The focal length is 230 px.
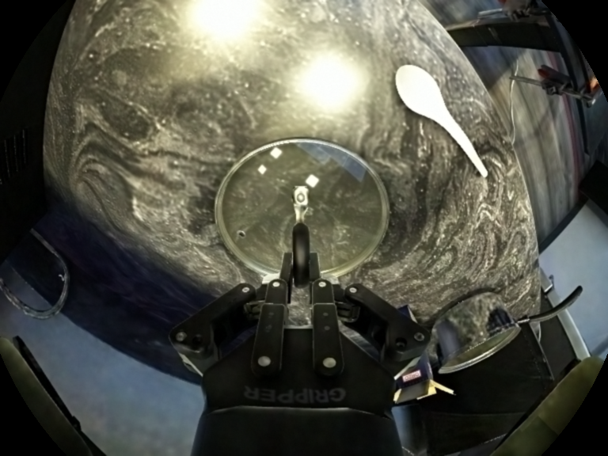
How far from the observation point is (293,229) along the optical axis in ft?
0.522

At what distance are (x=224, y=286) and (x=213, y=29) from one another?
11.48 inches

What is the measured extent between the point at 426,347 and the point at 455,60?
0.690ft

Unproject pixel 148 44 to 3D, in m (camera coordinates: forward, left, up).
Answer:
(0.112, 0.130, 0.153)

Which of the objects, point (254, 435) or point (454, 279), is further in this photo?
point (454, 279)

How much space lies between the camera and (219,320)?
0.107 m

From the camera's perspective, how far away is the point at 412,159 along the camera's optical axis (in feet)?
0.595

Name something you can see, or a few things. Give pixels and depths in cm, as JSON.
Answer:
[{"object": "silver pot", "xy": [483, 326], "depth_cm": 25.3}, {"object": "clear pot lid", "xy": [309, 191], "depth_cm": 17.1}, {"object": "white spoon", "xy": [415, 93], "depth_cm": 14.5}]

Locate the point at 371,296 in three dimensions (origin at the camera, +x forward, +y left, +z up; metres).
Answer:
(0.120, -0.038, -0.039)

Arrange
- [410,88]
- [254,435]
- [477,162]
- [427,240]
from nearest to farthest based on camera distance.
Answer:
[254,435] → [410,88] → [477,162] → [427,240]

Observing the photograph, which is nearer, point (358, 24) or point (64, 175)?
point (358, 24)

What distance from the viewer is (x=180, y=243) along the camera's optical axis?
9.60 inches

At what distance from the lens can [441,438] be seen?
40.6 centimetres

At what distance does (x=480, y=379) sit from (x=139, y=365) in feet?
2.985

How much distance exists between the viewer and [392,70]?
136 millimetres

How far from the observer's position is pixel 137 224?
0.743 feet

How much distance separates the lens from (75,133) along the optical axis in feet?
0.483

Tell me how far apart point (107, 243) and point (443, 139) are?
439 mm
